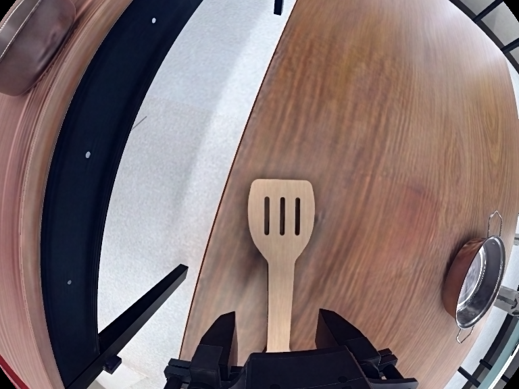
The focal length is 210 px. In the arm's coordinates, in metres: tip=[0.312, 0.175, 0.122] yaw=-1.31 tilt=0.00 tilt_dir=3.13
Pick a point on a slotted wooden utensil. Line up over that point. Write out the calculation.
Slotted wooden utensil: at (280, 283)
Spot straight below the gripper: (275, 307)
Gap right in the image: about 0.004 m
Gap up in the image: about 0.019 m
Image right, in the arm's axes = (cos(yaw), sin(yaw)) = (cos(-1.31), sin(-1.31)) = (0.258, -0.966)
Image up, in the arm's axes = (-sin(yaw), cos(yaw)) = (0.966, 0.258)
Move = gap right * image right + gap up * image up = 0.004 * (0.258, -0.966) + 0.019 * (0.966, 0.258) = (0.019, 0.001) m
New position = tip + move = (0.312, 0.175) + (0.019, 0.001) = (0.331, 0.176) m
Distance to move = sqrt(0.019^2 + 0.001^2) = 0.019 m
Already lined up (within 0.02 m)? 0.019 < 0.02, so yes
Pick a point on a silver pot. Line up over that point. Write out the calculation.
Silver pot: at (472, 292)
Spot straight below the gripper: (275, 307)
Gap right in the image: about 0.236 m
Gap up in the image: about -0.036 m, after correcting for the viewing angle (in raw pixels, the point is above the landing spot)
Image right, in the arm's axes = (cos(yaw), sin(yaw)) = (cos(-1.31), sin(-1.31)) = (0.258, -0.966)
Image up, in the arm's axes = (-sin(yaw), cos(yaw)) = (0.966, 0.258)
Move = gap right * image right + gap up * image up = 0.236 * (0.258, -0.966) + (-0.036) * (0.966, 0.258) = (0.026, -0.237) m
New position = tip + move = (0.312, 0.175) + (0.026, -0.237) = (0.338, -0.062) m
Distance to move = sqrt(0.026^2 + (-0.237)^2) = 0.238 m
Already lined up (within 0.02 m)? 0.238 >= 0.02, so no
